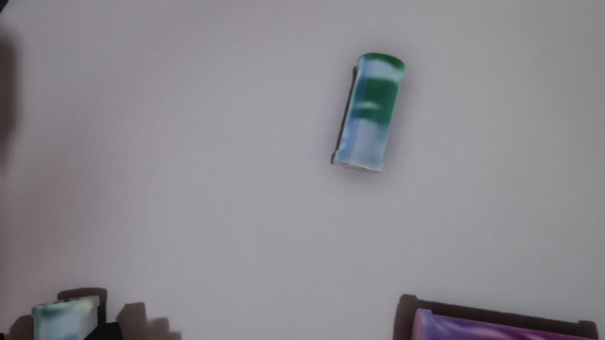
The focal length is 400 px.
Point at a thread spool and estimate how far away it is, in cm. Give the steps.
Pixel: (362, 116)
Opposite edges: (356, 170), (383, 54)
Apparent span = √((383 − 356)² + (170 − 54)²) = 119 px
Real span ≈ 3.6 cm
Depth = focal length × real span ÷ apparent span = 400 × 3.6 ÷ 119 = 12.1 cm
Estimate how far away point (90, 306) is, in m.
0.13
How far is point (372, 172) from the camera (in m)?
0.12
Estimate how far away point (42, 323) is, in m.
0.12
